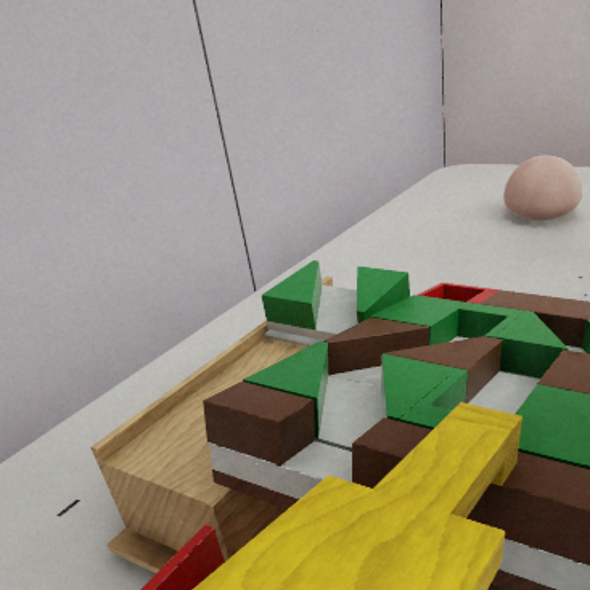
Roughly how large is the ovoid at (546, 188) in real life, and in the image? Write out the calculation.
Real size ~ 6.6 cm
Opposite edges: (505, 188), (581, 188)
Size in pixels = 581 - 505 = 76 px
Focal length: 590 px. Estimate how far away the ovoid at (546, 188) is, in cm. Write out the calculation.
Distance from the camera = focal length * real size / size in pixels = 590 * 6.6 / 76 = 51.2 cm
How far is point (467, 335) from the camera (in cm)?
28.3
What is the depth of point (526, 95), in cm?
69.8
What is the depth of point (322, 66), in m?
0.52
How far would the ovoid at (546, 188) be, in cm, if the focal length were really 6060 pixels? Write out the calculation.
Distance from the camera = focal length * real size / size in pixels = 6060 * 6.6 / 76 = 526.3 cm
